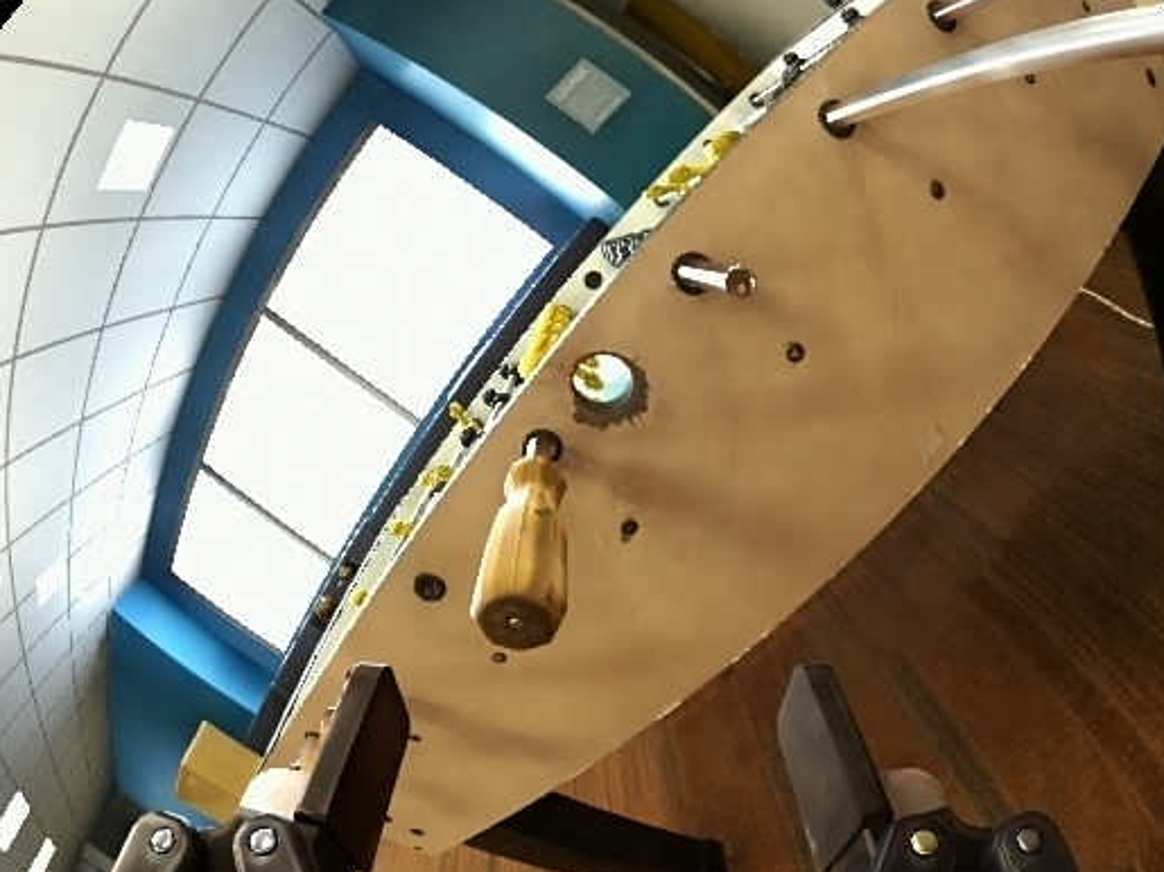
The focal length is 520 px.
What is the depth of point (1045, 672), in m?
0.559
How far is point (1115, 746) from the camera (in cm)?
38.7
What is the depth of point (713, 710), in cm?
115.9
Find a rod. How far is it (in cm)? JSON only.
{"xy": [939, 80], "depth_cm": 14.1}
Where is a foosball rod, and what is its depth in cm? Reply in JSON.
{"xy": [520, 561], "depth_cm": 19.1}
